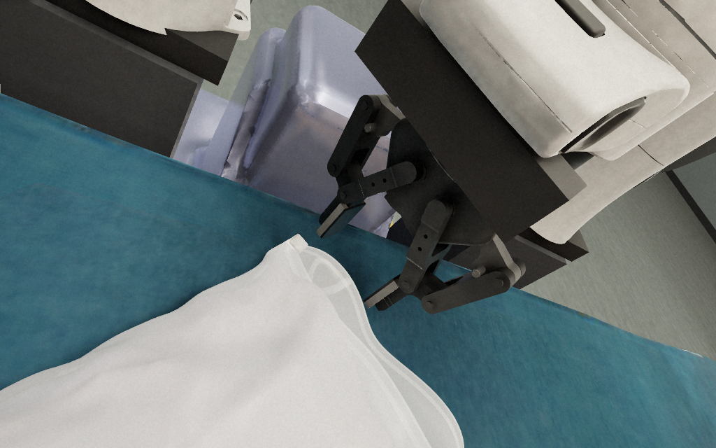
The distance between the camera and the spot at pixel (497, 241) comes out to 22 cm.
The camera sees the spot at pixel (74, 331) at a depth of 20 cm.
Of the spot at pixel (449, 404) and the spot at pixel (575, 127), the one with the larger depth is the spot at pixel (449, 404).
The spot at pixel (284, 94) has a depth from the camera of 42 cm.
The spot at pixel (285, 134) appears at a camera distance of 43 cm.
